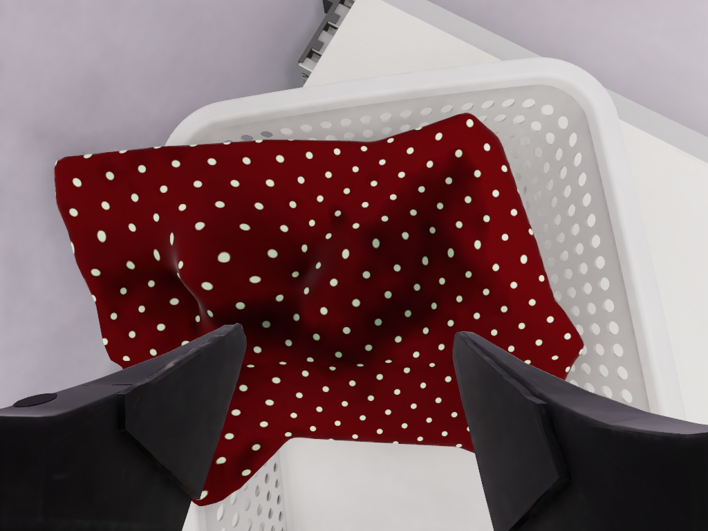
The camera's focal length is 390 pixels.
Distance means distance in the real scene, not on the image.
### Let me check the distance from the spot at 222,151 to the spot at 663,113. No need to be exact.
35 centimeters.

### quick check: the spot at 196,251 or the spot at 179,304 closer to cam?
The spot at 196,251.

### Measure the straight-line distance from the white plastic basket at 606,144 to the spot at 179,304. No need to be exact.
25 centimeters.

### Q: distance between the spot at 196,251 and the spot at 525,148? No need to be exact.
23 centimeters.

